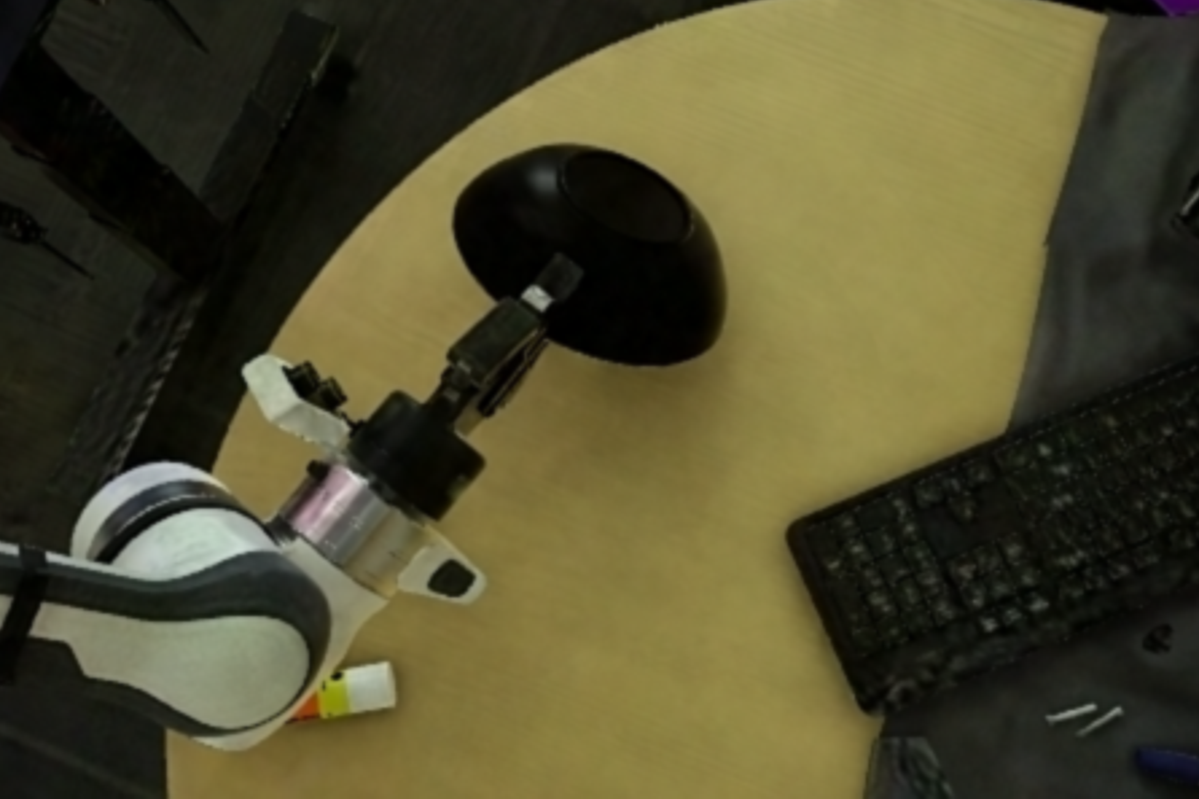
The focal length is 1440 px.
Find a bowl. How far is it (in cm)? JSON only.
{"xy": [657, 254], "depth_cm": 91.4}
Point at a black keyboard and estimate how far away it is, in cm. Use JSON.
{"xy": [1181, 509], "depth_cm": 99.1}
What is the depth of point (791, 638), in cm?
99.8
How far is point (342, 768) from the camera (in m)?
0.978
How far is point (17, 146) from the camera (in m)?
1.243
